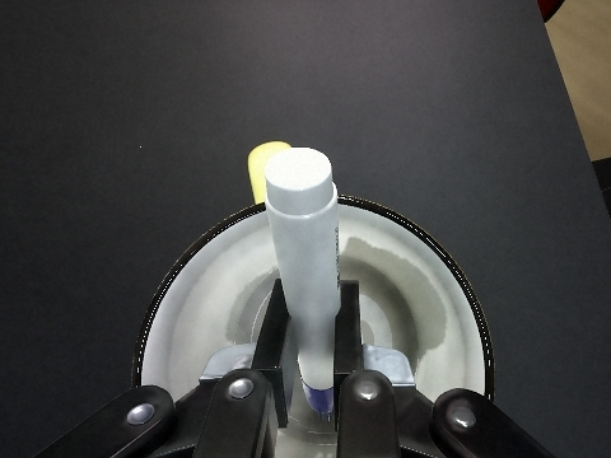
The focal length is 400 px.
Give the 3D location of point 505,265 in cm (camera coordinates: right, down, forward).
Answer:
(10.0, 1.8, 18.8)

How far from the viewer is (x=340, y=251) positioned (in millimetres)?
171

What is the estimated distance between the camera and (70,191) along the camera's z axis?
0.714 feet

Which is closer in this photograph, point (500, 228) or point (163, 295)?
point (163, 295)

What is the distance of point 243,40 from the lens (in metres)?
0.227

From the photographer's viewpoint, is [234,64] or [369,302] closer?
[369,302]

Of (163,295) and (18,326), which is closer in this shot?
(163,295)

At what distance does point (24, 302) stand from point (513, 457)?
22.3cm

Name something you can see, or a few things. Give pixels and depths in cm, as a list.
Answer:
- white marker (292,225): 7.6 cm

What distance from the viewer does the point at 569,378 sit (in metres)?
0.175

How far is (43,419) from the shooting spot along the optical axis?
0.196 metres

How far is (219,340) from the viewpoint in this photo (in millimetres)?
158

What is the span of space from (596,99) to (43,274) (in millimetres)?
1218

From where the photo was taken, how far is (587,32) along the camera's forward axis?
39.46 inches

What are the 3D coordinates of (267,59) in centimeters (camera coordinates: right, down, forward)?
(-2.0, -9.4, 22.3)

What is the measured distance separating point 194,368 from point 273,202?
8.2cm

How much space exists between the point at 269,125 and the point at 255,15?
6.8cm

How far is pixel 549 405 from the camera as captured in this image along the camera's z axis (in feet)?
0.569
